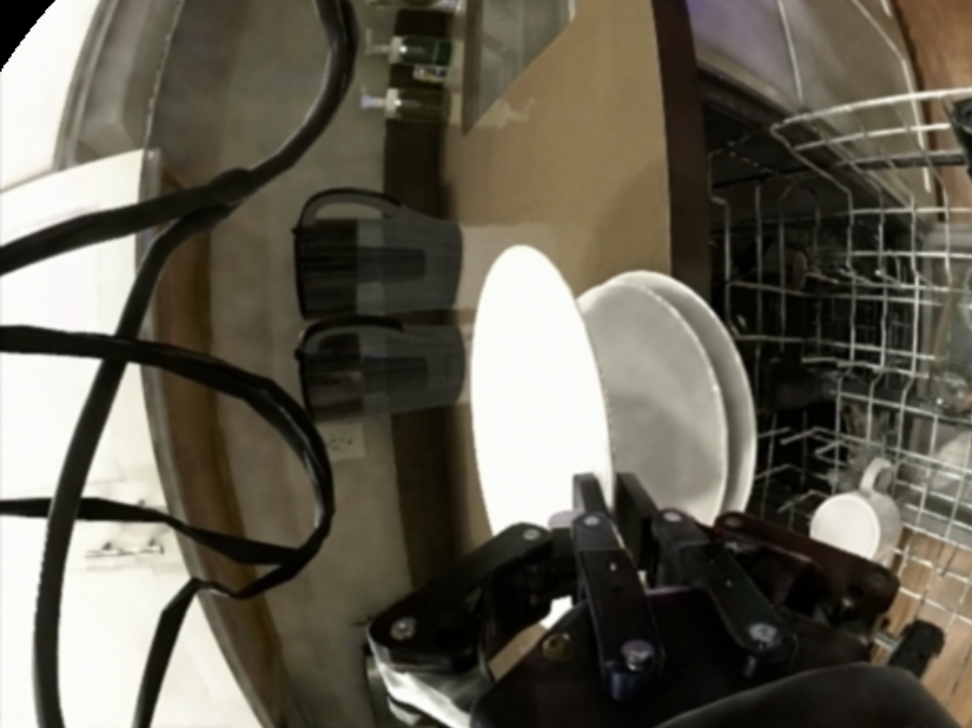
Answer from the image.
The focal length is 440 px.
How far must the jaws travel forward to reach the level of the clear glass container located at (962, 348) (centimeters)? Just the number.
5.0
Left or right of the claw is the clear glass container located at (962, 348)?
right
